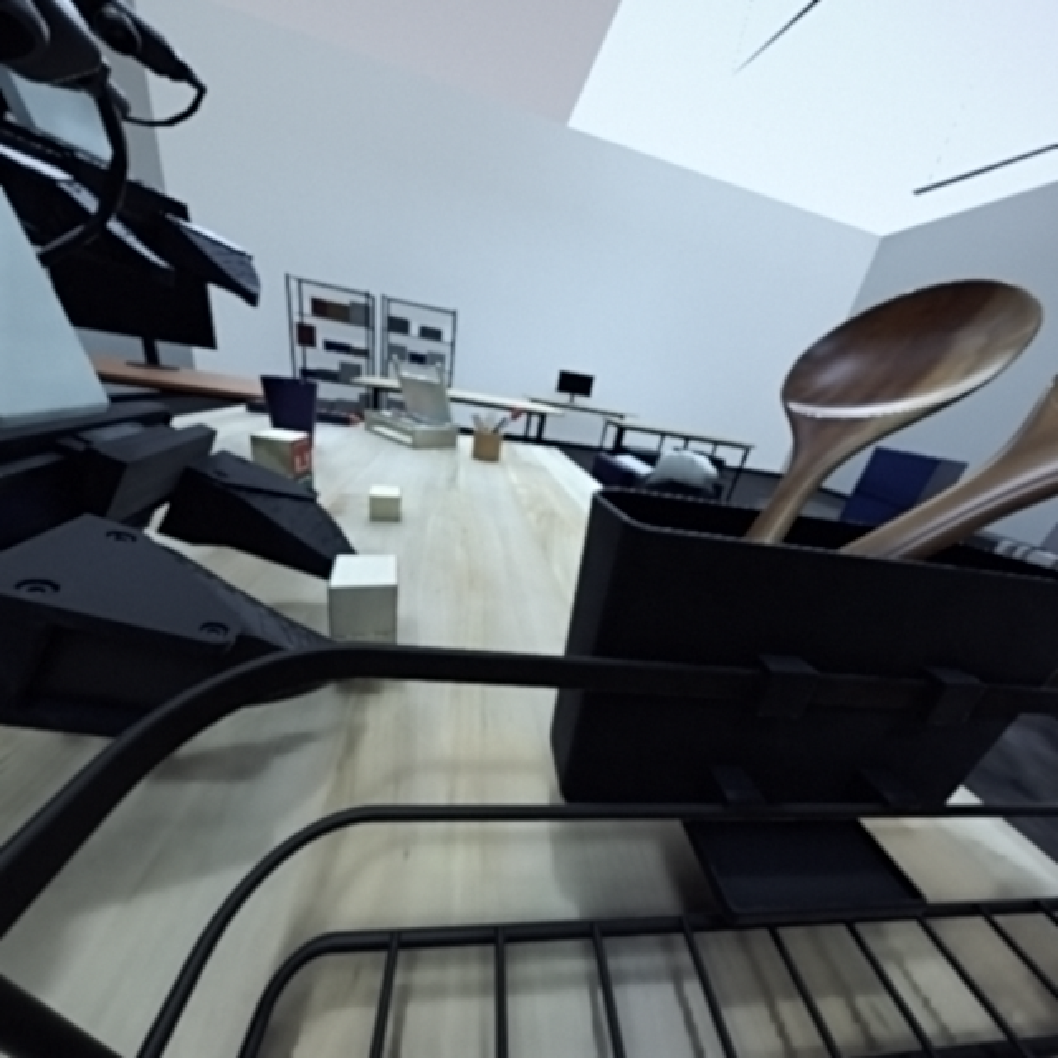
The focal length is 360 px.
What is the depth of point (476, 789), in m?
0.15
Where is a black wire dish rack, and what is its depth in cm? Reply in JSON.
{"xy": [19, 890], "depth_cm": 4.2}
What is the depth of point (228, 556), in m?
0.27
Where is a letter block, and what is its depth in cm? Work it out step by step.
Position in the image: (369, 586)
Edge pixels: (362, 555), (362, 634)
Size in the image = 634 − 555 = 79 px
Physical size ≈ 4.0 cm
Distance = focal length × physical size ÷ size in the image = 360 × 4.0 ÷ 79 = 18.2 cm
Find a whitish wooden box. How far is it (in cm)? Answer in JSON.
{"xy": [384, 424], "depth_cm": 80.3}
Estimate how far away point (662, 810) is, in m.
0.10
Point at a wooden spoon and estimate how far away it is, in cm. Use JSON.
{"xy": [972, 331], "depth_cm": 13.3}
